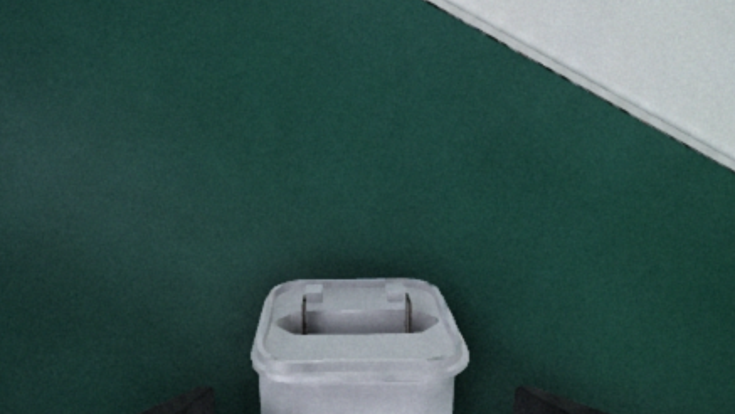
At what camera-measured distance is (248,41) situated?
0.118 meters

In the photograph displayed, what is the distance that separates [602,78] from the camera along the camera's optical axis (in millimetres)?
120

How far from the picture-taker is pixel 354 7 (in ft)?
0.393

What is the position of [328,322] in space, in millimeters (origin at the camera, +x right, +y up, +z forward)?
(-7, -21, 100)

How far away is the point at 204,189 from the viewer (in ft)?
0.372

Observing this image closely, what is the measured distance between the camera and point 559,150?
0.119m

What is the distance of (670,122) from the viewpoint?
0.121 m

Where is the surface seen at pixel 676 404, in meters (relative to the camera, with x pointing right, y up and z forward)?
(0.061, -0.039, 0.114)

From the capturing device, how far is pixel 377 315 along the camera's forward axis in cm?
10.0

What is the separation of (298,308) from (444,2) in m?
0.070

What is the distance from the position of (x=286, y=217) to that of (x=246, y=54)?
0.035 metres

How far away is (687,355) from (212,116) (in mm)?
107

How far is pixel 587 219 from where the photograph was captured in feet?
0.386

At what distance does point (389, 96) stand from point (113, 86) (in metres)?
0.057

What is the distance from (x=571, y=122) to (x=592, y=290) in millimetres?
35

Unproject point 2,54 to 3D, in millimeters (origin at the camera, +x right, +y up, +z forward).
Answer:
(-76, 32, 114)

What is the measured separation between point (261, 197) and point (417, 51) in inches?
1.75

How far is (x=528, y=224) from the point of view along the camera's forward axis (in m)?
0.117
